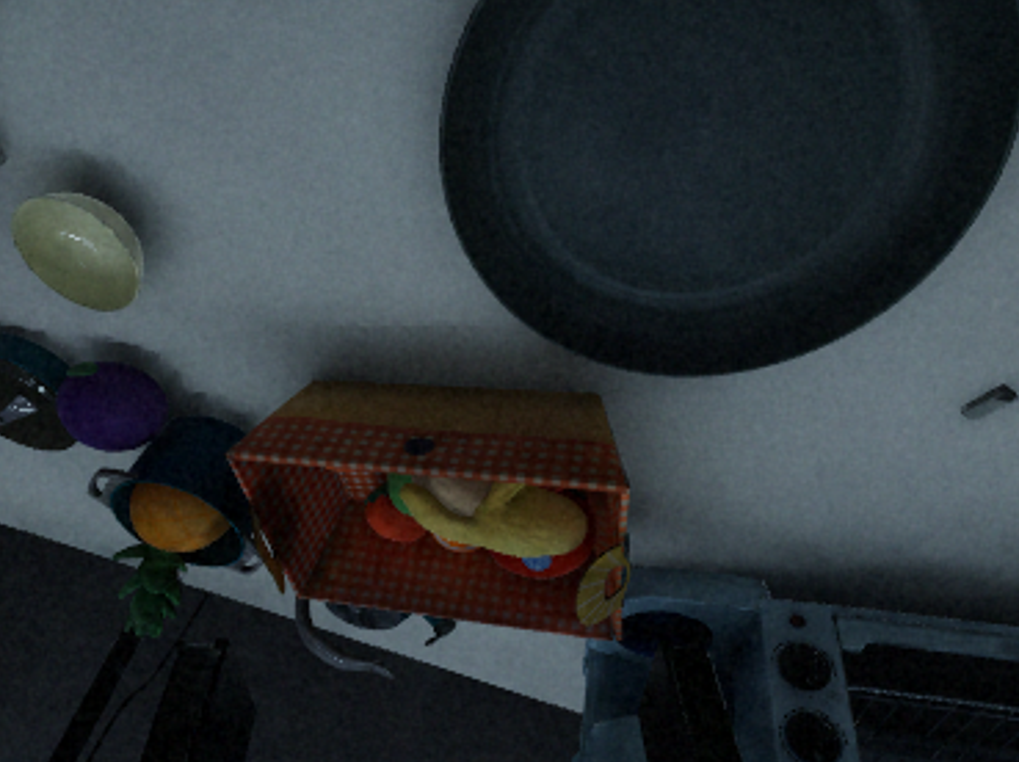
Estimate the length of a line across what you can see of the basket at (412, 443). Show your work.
Real size ~ 26.1 cm
Edges: (246, 498), (626, 517)
Apparent size = sqrt((626 - 246)**2 + (517 - 498)**2) = 380 px
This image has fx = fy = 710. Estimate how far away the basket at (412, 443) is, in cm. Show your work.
Distance from the camera = focal length * real size / apparent size = 710 * 26.1 / 380 = 48.8 cm
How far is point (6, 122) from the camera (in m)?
0.427
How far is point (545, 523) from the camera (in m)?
0.450
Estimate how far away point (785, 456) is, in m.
0.501
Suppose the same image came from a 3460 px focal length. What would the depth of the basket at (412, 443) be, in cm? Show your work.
Distance from the camera = focal length * real size / apparent size = 3460 * 26.1 / 380 = 237.6 cm
